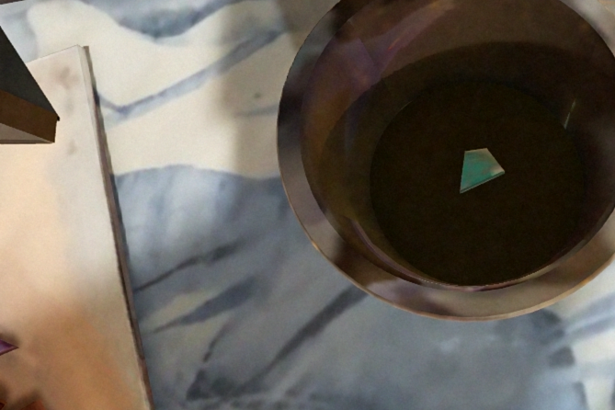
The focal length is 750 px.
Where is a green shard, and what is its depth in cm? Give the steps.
Pixel: (482, 166)
Opposite edges: (468, 150), (482, 182)
Size in pixels = sqrt((482 - 468)^2 + (182 - 150)^2) = 35 px
Real size ≈ 1.1 cm
Distance from the camera = focal length * real size / size in pixels = 750 * 1.1 / 35 = 23.6 cm
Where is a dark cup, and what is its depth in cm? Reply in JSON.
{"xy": [378, 180], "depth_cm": 25.0}
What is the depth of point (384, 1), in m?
0.174
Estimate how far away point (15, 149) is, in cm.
27.7
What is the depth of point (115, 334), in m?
0.253
